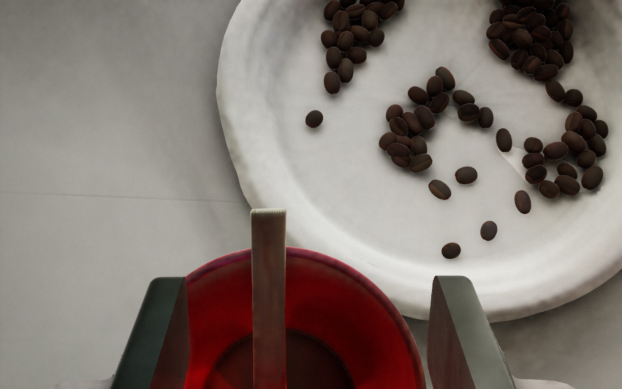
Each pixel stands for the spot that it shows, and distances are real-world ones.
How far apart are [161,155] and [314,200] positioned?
0.078 metres

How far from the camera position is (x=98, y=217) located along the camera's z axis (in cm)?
33.7

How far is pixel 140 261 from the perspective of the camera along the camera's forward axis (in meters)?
0.331

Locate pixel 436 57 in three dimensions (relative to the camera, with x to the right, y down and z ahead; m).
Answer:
(0.064, -0.070, 0.367)

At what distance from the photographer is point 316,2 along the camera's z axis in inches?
14.65

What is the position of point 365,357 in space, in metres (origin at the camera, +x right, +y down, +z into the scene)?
(0.020, 0.060, 0.265)

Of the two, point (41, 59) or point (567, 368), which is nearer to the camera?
point (567, 368)

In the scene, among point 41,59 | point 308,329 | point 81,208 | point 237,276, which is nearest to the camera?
point 237,276

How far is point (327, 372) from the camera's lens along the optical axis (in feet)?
1.024

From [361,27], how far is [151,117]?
0.115 m

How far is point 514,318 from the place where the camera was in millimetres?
310

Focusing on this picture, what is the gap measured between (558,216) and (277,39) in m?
0.161

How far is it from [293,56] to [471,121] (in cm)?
9.4

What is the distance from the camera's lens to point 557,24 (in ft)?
1.219

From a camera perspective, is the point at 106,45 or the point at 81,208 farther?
the point at 106,45

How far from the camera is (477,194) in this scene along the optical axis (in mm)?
344

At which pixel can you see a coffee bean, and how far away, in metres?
[522, 203], 0.340 metres

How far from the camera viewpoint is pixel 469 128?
0.356m
